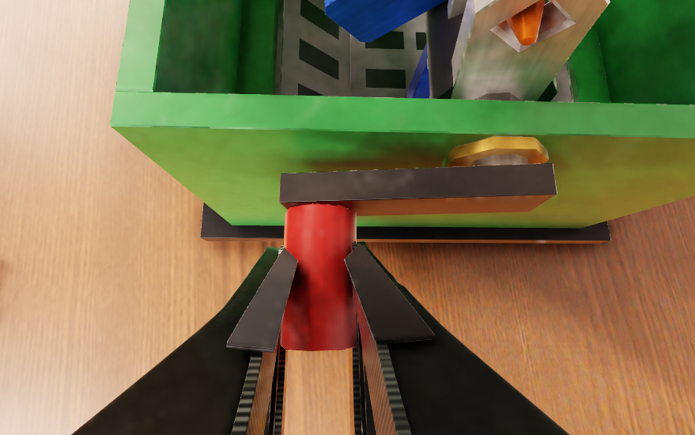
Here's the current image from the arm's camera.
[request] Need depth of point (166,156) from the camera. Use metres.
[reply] 0.092
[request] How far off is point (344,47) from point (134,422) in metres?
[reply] 0.174
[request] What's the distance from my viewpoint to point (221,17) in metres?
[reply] 0.126
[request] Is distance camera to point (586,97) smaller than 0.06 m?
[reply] No
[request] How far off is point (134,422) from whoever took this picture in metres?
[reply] 0.037
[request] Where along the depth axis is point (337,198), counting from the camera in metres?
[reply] 0.083
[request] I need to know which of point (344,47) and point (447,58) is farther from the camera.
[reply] point (344,47)
